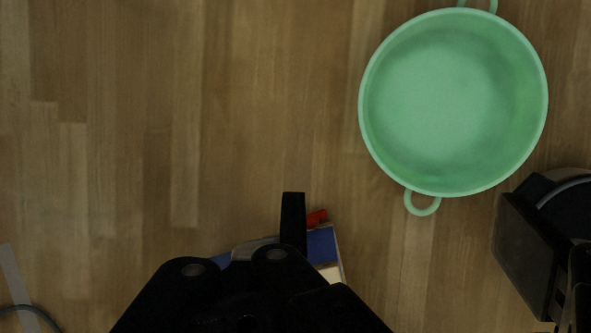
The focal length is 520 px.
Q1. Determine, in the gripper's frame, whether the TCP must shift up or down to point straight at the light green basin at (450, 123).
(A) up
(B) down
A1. B

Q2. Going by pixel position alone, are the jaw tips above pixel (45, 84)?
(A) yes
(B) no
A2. B

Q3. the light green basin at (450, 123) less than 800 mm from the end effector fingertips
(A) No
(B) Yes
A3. B

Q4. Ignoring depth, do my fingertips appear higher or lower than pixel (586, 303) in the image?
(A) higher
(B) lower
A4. A

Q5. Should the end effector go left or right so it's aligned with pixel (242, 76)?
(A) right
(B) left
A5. B

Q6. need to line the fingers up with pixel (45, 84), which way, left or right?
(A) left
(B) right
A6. A

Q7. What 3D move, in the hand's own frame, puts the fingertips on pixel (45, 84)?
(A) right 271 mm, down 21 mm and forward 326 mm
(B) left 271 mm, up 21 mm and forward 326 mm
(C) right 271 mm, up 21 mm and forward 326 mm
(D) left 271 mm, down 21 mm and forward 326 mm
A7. D

